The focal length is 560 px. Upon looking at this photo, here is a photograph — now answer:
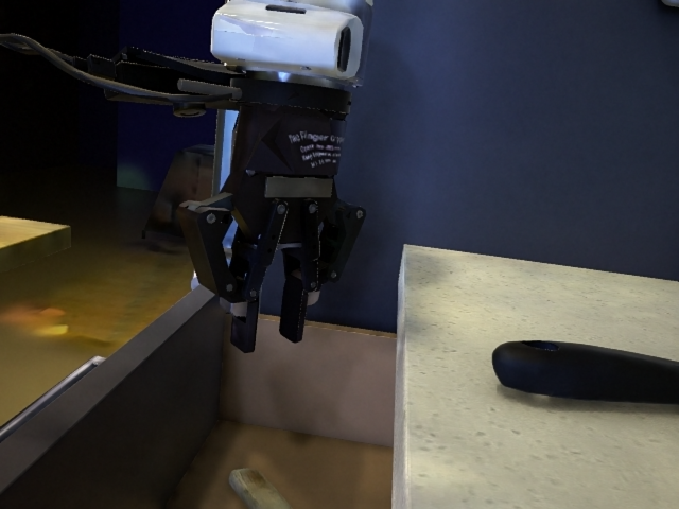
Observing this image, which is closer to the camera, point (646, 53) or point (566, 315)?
point (566, 315)

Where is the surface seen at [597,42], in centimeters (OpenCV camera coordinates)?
(21.8, -17.9, 47.2)

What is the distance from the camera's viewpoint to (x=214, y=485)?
0.451 m

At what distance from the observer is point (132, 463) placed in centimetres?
34.9

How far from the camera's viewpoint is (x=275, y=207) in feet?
1.149

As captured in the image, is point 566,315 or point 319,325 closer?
point 566,315

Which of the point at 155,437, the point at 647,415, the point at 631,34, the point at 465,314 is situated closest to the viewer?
the point at 647,415

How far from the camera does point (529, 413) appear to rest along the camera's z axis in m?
0.233

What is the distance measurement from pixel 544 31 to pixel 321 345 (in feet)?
1.102

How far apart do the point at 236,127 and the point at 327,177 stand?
0.069 m

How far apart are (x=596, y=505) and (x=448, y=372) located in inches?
3.66

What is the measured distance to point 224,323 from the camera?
51.9 centimetres

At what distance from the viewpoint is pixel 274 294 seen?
1.842 ft

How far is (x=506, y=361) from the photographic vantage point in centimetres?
23.6

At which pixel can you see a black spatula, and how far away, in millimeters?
[538,362], 233 millimeters

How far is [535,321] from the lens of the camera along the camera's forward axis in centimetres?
35.0

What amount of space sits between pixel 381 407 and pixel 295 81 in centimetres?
32.0

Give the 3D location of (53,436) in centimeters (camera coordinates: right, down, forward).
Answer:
(-13.4, 8.5, 26.2)
